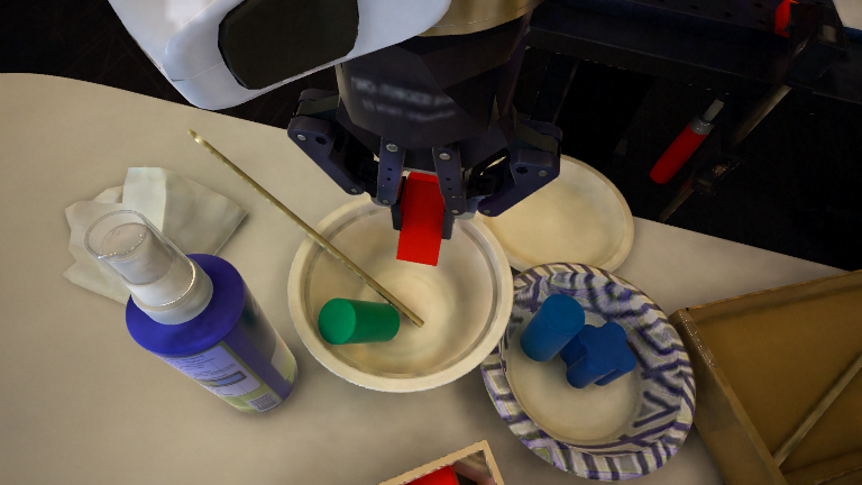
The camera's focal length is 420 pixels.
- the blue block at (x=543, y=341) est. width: 2.8 cm.
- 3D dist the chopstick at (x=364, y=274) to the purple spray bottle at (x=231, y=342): 12.5 cm.
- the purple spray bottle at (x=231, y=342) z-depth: 19.8 cm.
